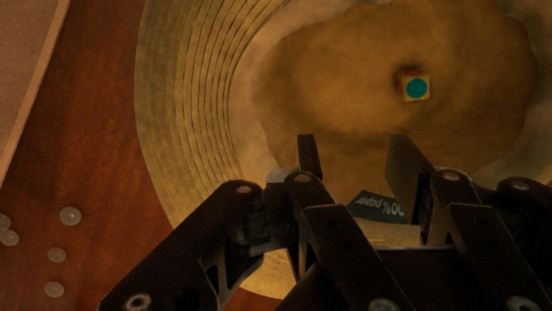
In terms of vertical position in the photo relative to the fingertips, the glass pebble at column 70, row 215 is further down.
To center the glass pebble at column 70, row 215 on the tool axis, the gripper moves 8.9 inches left and 5.6 inches down.
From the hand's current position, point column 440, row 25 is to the right.
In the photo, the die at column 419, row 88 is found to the right of the gripper.
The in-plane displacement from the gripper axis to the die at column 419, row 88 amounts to 3.2 inches right and 0.4 inches down.
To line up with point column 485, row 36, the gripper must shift right.
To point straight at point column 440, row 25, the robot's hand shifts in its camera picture up.
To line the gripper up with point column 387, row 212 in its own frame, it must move 2.9 inches down.
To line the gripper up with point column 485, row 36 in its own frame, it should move 5.0 inches right and 1.0 inches up.
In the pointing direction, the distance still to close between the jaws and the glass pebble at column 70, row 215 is 6.5 inches.
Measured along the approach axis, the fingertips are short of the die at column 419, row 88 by 5.6 inches.
